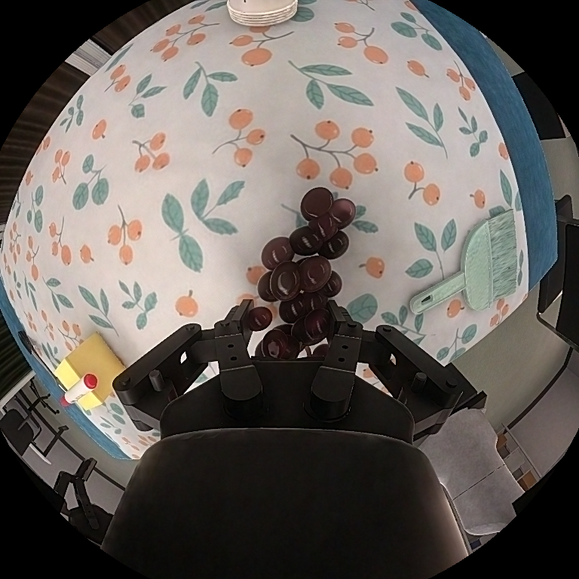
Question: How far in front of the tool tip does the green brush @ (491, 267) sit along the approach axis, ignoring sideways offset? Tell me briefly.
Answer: Close to 42mm.

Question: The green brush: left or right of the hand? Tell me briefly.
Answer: Hmm, right.

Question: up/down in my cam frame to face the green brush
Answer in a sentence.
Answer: Shift up.

